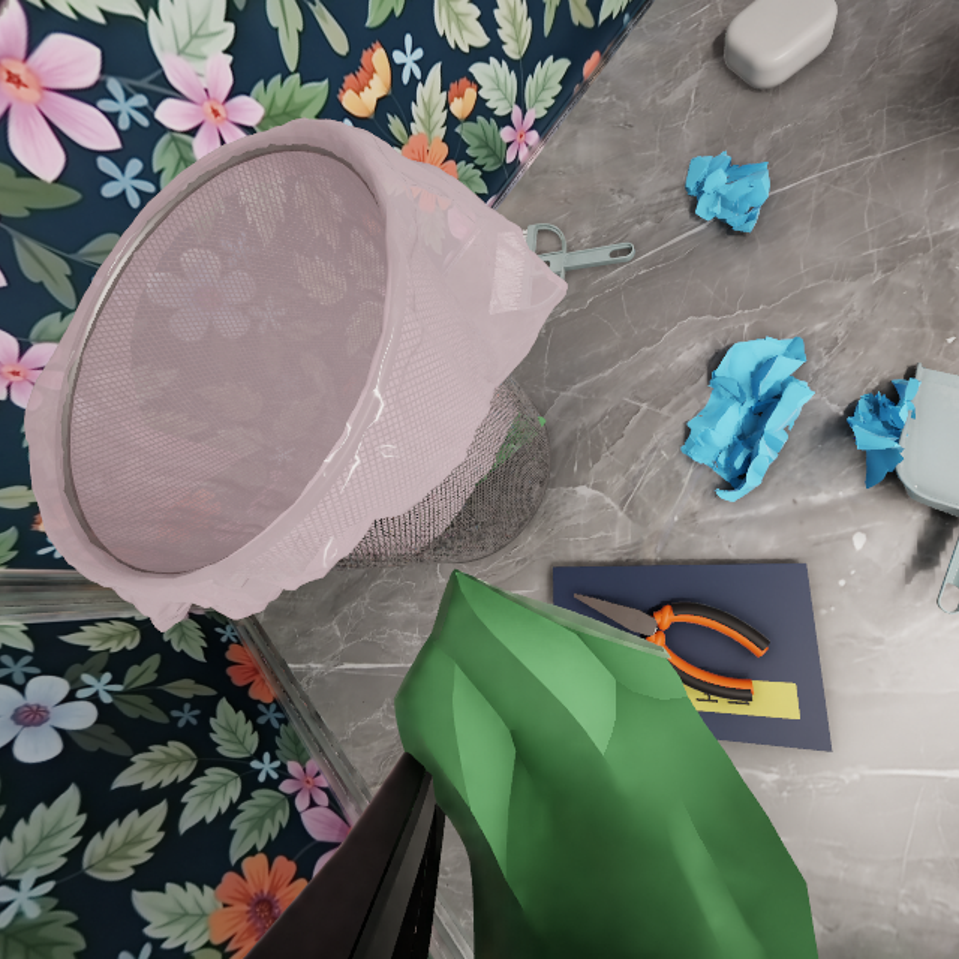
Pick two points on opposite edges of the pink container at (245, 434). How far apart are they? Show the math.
Actual span ≈ 26.4 cm
Opposite edges: (127, 600), (438, 167)
Span in pixels = sqrt((438 - 127)^2 + (600 - 167)^2) = 533 px
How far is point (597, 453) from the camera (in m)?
0.450
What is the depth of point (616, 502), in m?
0.433
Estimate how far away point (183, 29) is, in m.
0.324
